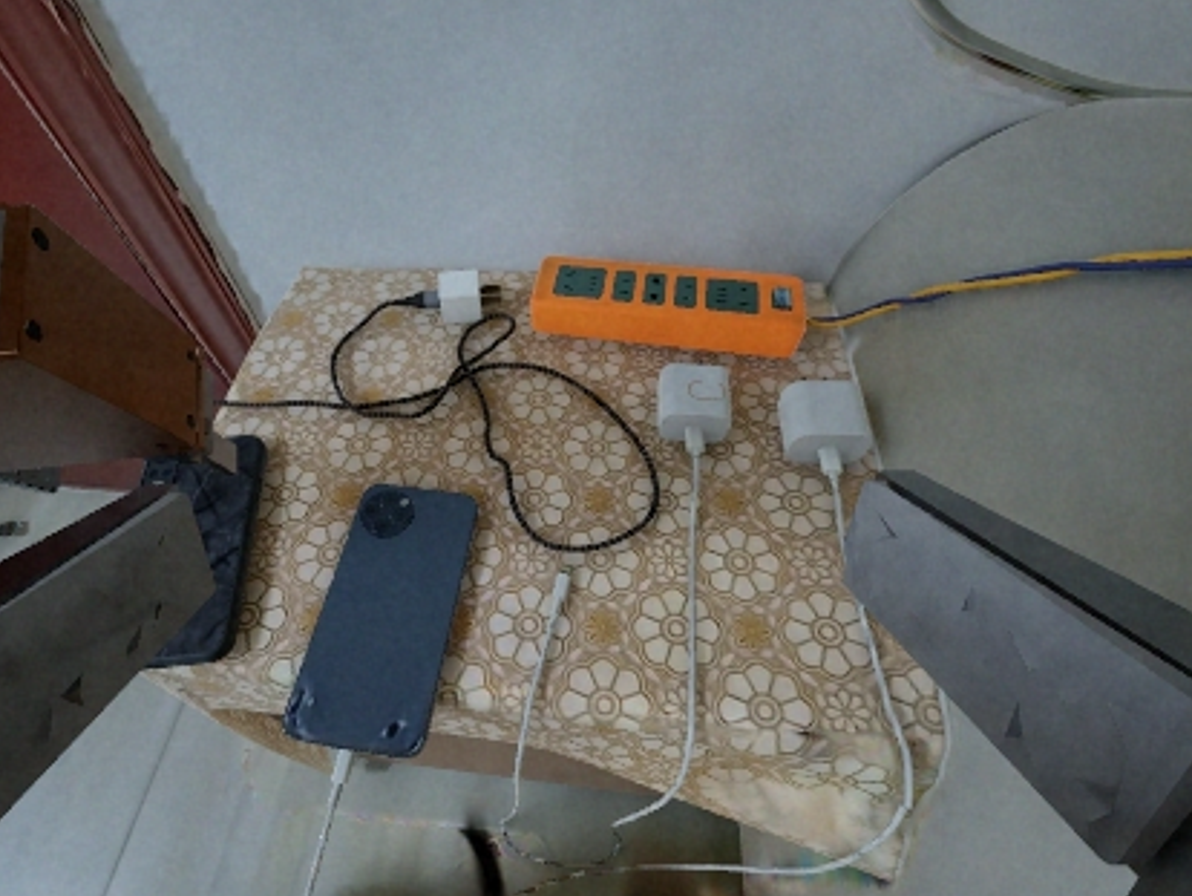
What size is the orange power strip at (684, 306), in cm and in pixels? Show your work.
Real size ≈ 18.5 cm
Edges: (533, 293), (805, 318)
Apparent size = √((805 - 533)² + (318 - 293)²) = 273 px
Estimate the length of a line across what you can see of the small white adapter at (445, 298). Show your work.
Real size ≈ 7.2 cm
Edges: (403, 298), (500, 298)
Apparent size = 500 - 403 = 97 px
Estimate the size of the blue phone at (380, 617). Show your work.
Real size ≈ 14.5 cm
Edges: (350, 748), (411, 487)
Apparent size = √((411 - 350)² + (748 - 487)²) = 268 px
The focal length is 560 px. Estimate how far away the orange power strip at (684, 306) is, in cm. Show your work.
Depth = focal length · real size / apparent size = 560 · 18.5 / 273 = 37.9 cm
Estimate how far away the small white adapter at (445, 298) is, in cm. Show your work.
Depth = focal length · real size / apparent size = 560 · 7.2 / 97 = 41.6 cm
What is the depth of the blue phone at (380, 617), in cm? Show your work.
Depth = focal length · real size / apparent size = 560 · 14.5 / 268 = 30.3 cm
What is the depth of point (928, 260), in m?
0.332
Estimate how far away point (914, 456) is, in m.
0.313
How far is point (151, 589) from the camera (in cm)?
6.4
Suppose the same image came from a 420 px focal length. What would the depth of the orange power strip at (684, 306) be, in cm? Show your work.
Depth = focal length · real size / apparent size = 420 · 18.5 / 273 = 28.5 cm
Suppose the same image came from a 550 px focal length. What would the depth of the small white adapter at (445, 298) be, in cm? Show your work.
Depth = focal length · real size / apparent size = 550 · 7.2 / 97 = 40.8 cm
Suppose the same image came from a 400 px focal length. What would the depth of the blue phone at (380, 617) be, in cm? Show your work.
Depth = focal length · real size / apparent size = 400 · 14.5 / 268 = 21.6 cm
